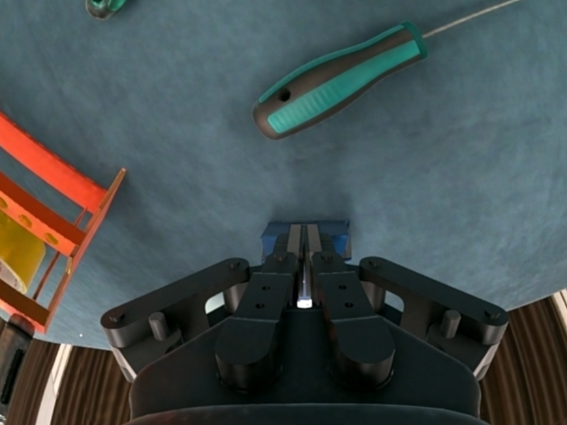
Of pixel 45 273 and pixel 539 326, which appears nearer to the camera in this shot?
pixel 45 273

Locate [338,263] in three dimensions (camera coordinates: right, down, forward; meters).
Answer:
(0.021, 0.019, 0.108)

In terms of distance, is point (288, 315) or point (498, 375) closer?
point (288, 315)

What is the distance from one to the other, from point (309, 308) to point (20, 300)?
15.3cm

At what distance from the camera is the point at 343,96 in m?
0.109

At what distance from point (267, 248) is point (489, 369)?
0.638 metres

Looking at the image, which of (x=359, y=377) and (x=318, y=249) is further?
(x=318, y=249)

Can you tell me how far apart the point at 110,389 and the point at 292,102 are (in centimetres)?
100.1

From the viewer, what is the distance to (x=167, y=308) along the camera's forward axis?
0.083 m

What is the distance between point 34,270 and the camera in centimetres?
21.7

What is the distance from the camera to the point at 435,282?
8.9 centimetres

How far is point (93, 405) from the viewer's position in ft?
2.128

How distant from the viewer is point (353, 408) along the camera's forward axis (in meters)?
0.025

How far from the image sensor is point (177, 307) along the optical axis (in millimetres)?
86

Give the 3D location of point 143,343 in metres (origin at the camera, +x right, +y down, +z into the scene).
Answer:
(-0.042, 0.039, 0.076)

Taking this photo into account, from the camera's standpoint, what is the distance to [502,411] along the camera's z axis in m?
0.385
